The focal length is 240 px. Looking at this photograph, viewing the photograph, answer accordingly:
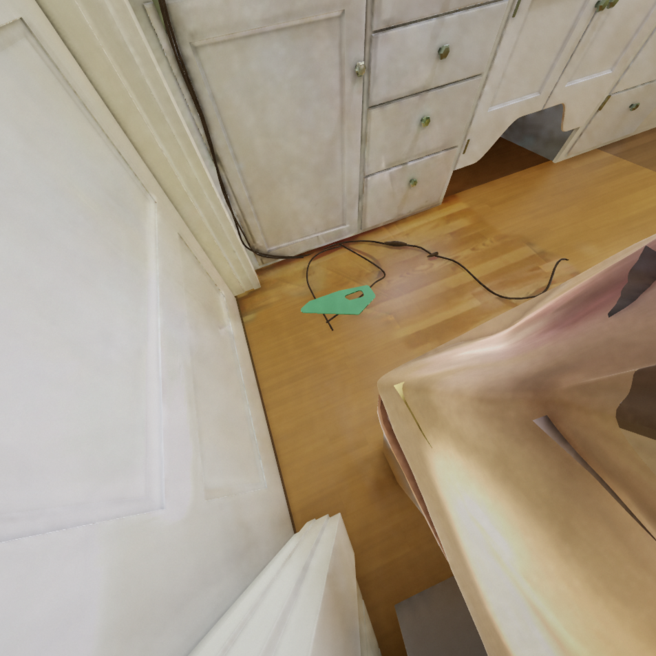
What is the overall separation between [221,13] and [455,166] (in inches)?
40.09

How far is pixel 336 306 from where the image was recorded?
0.360m

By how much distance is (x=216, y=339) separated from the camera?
24.89 inches

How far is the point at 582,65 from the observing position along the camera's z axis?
0.954 meters

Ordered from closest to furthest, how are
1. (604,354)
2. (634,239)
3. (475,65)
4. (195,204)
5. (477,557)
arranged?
(604,354)
(477,557)
(195,204)
(475,65)
(634,239)

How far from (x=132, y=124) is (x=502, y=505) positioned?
86.4 centimetres

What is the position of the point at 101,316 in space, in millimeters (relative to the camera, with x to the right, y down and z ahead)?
(-269, -14, 271)

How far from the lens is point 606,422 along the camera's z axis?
67mm

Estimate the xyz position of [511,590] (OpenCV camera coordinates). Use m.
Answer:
(0.086, 0.125, 0.123)

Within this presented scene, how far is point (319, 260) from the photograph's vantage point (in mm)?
1136

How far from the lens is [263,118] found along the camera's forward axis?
2.233 feet

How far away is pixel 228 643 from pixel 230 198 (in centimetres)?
98.1

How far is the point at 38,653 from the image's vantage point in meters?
0.133

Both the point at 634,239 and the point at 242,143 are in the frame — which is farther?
the point at 634,239

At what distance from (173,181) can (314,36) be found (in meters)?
0.527

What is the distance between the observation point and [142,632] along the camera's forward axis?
0.625ft

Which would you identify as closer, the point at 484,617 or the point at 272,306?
the point at 484,617
